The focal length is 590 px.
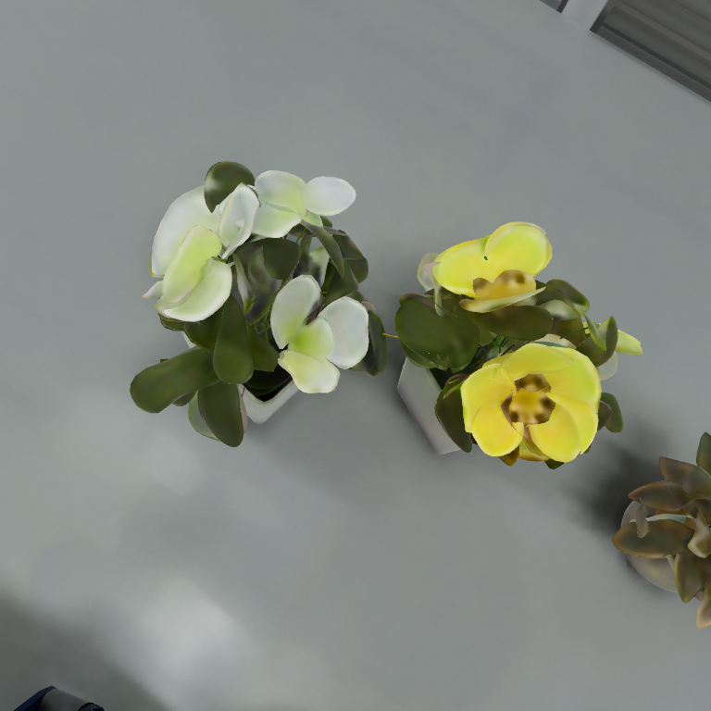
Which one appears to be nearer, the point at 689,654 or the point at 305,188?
the point at 305,188

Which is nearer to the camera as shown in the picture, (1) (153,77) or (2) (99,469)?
(2) (99,469)

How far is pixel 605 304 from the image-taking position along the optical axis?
0.448 meters

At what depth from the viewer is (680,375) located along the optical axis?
43.6 centimetres

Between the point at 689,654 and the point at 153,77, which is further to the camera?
the point at 153,77

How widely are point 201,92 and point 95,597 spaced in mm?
358

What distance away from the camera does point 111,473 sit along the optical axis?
1.105 feet

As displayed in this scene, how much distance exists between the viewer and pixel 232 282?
0.252m

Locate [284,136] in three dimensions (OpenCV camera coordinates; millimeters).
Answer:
(-54, -167, 450)

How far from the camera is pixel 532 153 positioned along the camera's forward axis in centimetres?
49.3

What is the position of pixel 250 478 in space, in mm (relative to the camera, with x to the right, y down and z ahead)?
(-62, 73, 350)

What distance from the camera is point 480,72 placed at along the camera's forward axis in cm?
51.7

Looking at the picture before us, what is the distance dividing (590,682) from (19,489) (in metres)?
0.342

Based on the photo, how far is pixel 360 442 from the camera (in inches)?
14.62

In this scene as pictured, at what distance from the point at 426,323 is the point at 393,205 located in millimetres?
192

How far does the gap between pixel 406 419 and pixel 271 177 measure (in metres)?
0.182

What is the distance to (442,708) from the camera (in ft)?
1.061

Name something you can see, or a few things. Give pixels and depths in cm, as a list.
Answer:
- white flowers [228,333]: 24.6 cm
- yellow flowers [521,333]: 24.6 cm
